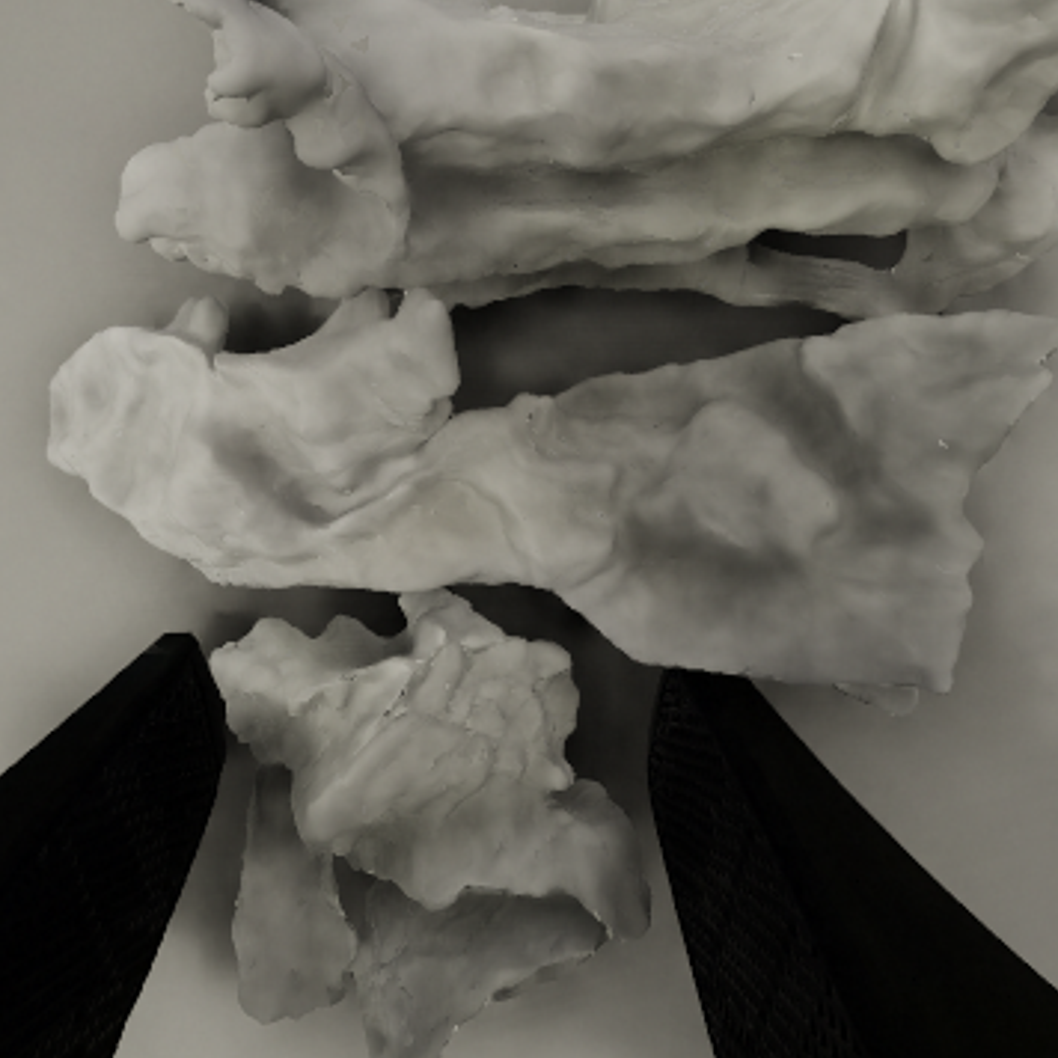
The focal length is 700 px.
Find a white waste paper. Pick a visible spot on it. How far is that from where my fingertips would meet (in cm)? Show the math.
Where the fingertips would meet: pixel (438, 689), depth ≈ 9.0 cm
White waste paper: pixel (450, 827), depth ≈ 7.8 cm
Forward = object depth − fingertip depth = 7.8 − 9.0 = -1.2 cm
Right of the fingertips ≈ 0.2 cm
Down from the fingertips ≈ 1.1 cm
Straight-line distance = √(forward² + right² + down²) = √((-1.2)² + 0.2² + 1.1²) = 1.6 cm
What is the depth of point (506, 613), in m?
0.095
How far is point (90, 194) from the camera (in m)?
0.090
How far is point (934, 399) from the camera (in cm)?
6.7
